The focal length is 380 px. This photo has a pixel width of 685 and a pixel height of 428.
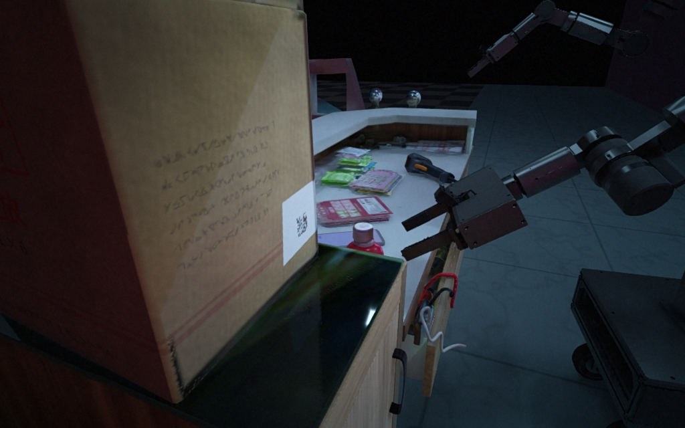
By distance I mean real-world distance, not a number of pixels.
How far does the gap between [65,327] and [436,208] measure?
1.759 ft

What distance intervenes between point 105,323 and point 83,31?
0.227 meters

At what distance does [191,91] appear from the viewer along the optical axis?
280 mm

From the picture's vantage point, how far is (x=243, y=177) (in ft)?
1.155

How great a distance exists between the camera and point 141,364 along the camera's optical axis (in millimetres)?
313

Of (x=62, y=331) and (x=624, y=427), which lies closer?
(x=62, y=331)

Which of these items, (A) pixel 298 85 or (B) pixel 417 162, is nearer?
(A) pixel 298 85

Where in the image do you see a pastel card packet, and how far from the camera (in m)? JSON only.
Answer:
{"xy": [375, 176], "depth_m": 1.259}

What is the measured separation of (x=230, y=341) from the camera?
367 millimetres

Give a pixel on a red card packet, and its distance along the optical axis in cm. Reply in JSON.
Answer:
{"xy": [362, 204], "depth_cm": 105.3}

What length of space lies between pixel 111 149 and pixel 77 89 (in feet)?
0.121

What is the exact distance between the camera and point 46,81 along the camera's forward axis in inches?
8.99

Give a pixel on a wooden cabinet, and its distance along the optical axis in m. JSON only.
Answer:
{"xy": [364, 413], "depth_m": 0.433}

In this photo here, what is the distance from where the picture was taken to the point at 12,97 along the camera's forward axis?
251mm

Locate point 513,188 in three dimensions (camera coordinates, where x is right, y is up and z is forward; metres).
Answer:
(0.252, 0.038, 0.556)

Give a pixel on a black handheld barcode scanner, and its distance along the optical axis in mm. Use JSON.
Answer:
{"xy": [421, 162], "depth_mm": 1322}

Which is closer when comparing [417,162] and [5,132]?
[5,132]

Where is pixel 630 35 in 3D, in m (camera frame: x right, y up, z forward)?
(0.962, 0.595, 1.261)

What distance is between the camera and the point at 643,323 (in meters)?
1.090

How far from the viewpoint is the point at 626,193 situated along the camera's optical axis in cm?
46.0

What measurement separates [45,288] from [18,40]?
22.2 cm
